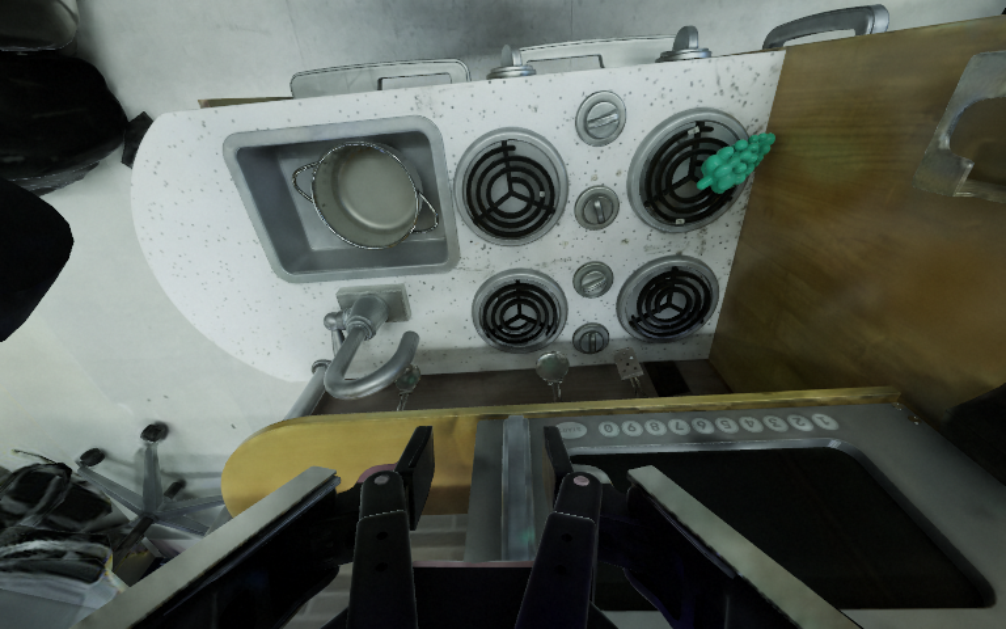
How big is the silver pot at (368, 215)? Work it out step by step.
Actual size: about 13.4 cm
Edges: (321, 219), (416, 171)
Apparent size = sqrt((416 - 321)^2 + (219 - 171)^2) = 106 px
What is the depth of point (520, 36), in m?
0.822
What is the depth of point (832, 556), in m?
0.198
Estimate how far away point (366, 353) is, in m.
0.570
